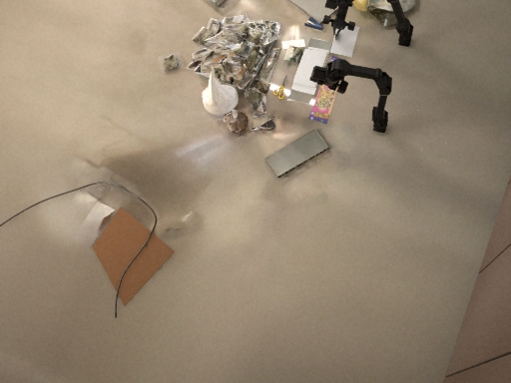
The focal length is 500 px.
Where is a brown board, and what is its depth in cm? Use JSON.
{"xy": [121, 249], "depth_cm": 254.6}
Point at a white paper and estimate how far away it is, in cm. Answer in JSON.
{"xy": [94, 229], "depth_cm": 261.3}
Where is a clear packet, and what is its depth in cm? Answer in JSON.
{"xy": [268, 62], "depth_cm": 292.1}
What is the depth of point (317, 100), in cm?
281.3
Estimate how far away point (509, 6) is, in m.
2.958
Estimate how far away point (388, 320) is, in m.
2.266
